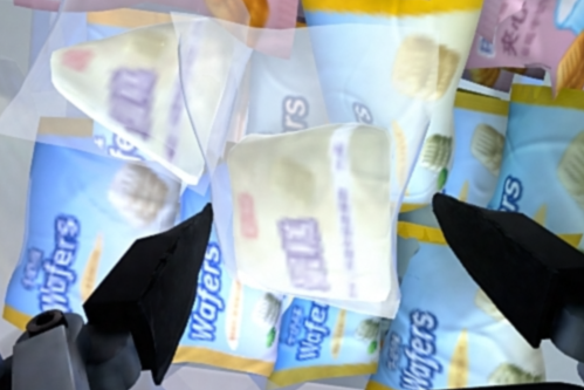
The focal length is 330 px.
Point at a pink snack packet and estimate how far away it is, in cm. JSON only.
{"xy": [574, 27], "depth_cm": 14.0}
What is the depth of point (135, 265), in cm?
7.7
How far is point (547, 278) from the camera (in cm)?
6.7
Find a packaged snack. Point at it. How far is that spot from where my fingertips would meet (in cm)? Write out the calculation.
Where the fingertips would meet: pixel (319, 199), depth ≈ 13.2 cm
Packaged snack: pixel (341, 121), depth ≈ 9.7 cm
Ahead = object depth - fingertip depth = 9.7 - 13.2 = -3.5 cm
Right of the fingertips ≈ 0.5 cm
Down from the fingertips ≈ -2.3 cm
Total distance = sqrt(ahead^2 + right^2 + down^2) = sqrt((-3.5)^2 + 0.5^2 + (-2.3)^2) = 4.2 cm
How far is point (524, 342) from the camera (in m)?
0.143
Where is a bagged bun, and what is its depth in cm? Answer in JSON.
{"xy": [116, 101], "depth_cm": 11.9}
